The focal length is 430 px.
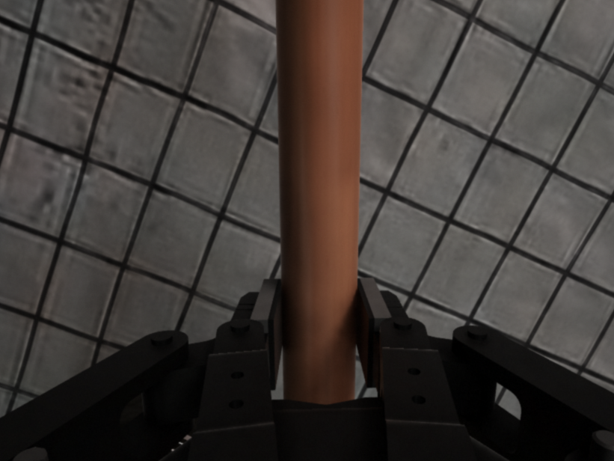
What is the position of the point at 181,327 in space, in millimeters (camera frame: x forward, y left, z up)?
(249, 70, -55)

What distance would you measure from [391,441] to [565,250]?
8.67 inches

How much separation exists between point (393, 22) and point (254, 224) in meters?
0.12

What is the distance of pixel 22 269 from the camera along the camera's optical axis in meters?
0.24

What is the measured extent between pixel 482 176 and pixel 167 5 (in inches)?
7.04

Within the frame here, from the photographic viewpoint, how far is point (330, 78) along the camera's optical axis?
121 mm

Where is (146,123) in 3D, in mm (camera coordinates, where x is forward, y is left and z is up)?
(222, 80, 54)

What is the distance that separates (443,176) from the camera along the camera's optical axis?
22.7 cm

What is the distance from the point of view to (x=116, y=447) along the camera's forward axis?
3.56 inches

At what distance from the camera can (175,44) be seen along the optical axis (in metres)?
0.21

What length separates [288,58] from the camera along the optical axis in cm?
12.3

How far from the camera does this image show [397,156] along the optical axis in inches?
8.83

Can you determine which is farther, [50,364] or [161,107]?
[50,364]

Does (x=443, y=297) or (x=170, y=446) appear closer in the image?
(x=170, y=446)

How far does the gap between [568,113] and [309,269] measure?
0.575 ft

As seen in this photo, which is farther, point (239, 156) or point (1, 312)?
point (1, 312)

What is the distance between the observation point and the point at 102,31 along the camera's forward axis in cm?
21.3

